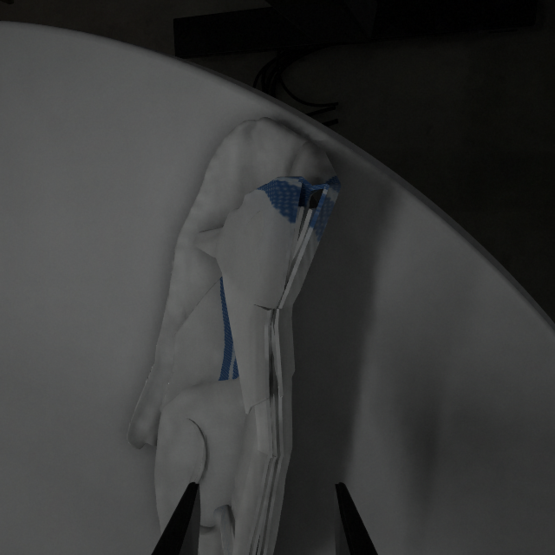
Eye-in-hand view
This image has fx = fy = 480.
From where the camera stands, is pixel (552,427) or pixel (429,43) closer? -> pixel (552,427)
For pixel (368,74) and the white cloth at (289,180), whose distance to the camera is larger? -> pixel (368,74)
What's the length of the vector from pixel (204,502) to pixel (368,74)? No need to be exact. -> approximately 79 cm
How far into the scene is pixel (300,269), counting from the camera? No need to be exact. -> approximately 16 cm
